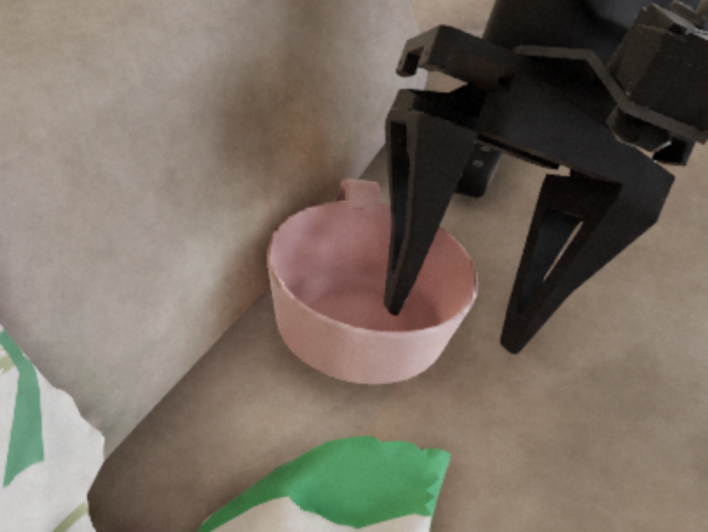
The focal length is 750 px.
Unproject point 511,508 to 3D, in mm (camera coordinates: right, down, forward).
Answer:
(57, 87, 270)

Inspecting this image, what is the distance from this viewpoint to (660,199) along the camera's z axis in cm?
26.0

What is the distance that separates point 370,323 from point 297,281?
0.037m

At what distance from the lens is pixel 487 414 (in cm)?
30.0

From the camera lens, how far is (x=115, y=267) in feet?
0.848

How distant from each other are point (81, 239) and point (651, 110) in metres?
0.178

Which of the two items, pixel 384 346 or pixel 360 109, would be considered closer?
pixel 384 346

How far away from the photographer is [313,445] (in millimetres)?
293

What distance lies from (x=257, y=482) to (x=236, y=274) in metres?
0.081

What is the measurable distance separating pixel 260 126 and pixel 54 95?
0.088 meters

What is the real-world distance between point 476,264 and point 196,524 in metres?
0.174

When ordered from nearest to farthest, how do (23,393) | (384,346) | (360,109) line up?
(23,393) → (384,346) → (360,109)

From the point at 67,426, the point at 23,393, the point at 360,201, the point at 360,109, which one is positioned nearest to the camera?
the point at 23,393

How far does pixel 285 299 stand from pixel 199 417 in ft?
0.221

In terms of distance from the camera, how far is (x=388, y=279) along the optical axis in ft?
0.964

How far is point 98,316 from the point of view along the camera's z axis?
0.833 ft

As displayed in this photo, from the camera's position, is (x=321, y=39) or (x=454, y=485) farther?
(x=321, y=39)

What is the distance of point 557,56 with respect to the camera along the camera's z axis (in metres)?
0.230

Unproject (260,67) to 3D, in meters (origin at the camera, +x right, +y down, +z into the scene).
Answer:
(-0.039, -0.082, 0.311)

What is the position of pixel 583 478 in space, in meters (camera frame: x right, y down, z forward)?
(0.085, 0.079, 0.278)

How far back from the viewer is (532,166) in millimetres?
413

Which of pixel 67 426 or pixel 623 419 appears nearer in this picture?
pixel 67 426

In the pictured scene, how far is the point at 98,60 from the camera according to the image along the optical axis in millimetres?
258
